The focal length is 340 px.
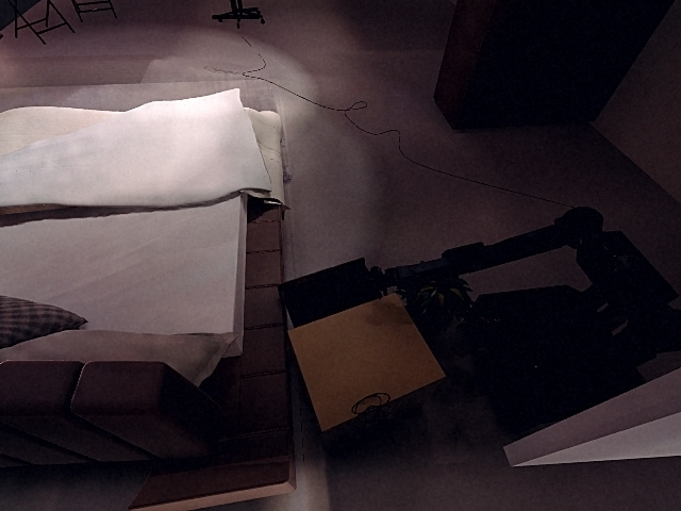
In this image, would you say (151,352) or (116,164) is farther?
(116,164)

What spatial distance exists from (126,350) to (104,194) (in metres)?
0.988

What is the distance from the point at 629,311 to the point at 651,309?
2.06 inches

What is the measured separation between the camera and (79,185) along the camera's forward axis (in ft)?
5.550

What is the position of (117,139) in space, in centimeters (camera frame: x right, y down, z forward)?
(-130.6, -67.6, 196.8)

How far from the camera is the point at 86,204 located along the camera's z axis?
1653mm

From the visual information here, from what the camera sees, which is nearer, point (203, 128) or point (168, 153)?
point (168, 153)

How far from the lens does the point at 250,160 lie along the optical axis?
1967 millimetres

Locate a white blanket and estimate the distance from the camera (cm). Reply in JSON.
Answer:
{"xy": [150, 142], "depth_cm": 199.8}

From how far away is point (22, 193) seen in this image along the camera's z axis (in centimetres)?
161.6

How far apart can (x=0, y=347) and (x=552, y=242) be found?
1873mm

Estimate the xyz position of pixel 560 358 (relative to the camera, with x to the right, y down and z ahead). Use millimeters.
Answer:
(786, 367, 1202)

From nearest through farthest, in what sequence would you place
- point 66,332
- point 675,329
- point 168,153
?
1. point 675,329
2. point 66,332
3. point 168,153

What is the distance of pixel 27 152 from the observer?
5.972ft

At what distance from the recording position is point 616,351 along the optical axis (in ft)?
3.422

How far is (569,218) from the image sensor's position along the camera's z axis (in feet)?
3.907

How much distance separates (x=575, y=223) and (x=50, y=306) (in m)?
1.936

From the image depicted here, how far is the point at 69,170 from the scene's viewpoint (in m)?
1.746
